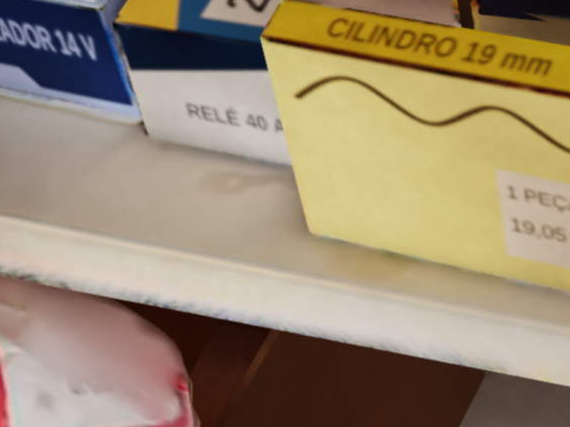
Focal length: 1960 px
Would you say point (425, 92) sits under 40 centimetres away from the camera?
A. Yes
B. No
B
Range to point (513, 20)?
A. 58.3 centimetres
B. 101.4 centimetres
A
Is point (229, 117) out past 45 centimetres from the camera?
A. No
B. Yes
B
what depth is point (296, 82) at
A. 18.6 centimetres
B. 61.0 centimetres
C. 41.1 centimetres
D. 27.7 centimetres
B
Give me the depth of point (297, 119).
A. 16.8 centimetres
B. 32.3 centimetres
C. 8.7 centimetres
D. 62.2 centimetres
D
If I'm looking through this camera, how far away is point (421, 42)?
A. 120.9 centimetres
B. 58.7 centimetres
B
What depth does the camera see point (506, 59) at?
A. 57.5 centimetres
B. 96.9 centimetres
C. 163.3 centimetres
A
